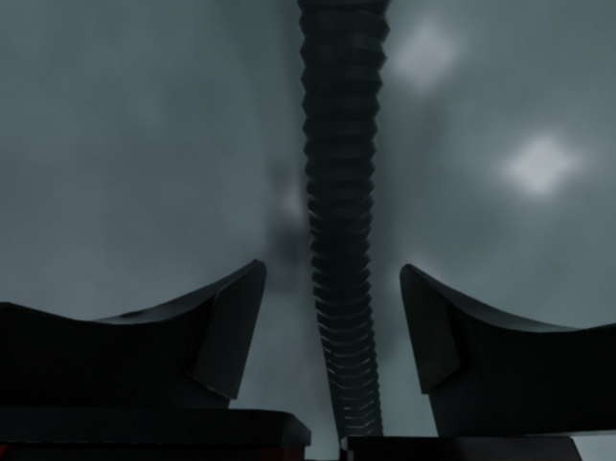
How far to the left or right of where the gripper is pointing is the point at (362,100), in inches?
I'd say 0.5 in to the right.
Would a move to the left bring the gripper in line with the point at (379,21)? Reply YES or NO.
NO.
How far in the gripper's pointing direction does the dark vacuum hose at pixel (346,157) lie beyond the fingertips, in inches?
The dark vacuum hose at pixel (346,157) is 0.5 in ahead.
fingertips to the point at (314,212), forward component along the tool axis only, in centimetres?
1.0 cm in the pointing direction.
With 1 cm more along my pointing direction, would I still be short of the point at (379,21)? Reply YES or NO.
YES.
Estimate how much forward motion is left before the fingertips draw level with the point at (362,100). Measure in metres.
0.024 m along the approach axis.
